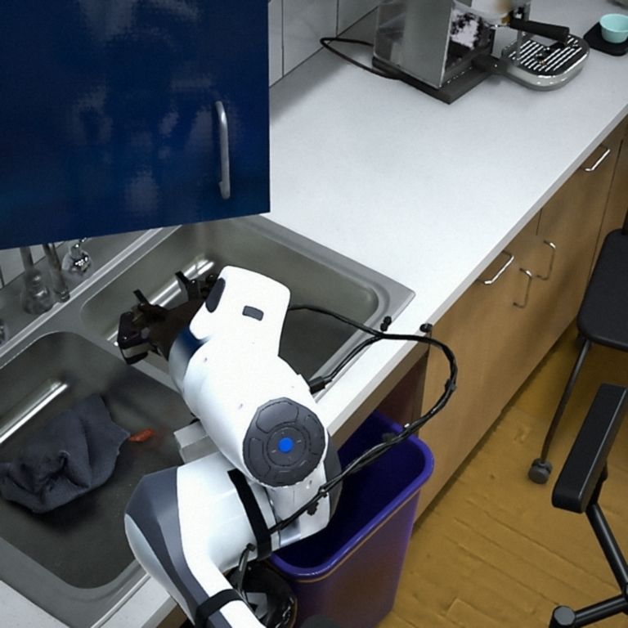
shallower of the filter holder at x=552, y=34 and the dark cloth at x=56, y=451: The dark cloth
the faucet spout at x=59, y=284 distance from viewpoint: 1.71 m
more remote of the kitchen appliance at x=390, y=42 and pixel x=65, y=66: The kitchen appliance at x=390, y=42
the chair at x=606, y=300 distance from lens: 2.61 m
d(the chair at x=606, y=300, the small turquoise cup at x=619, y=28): 0.61 m
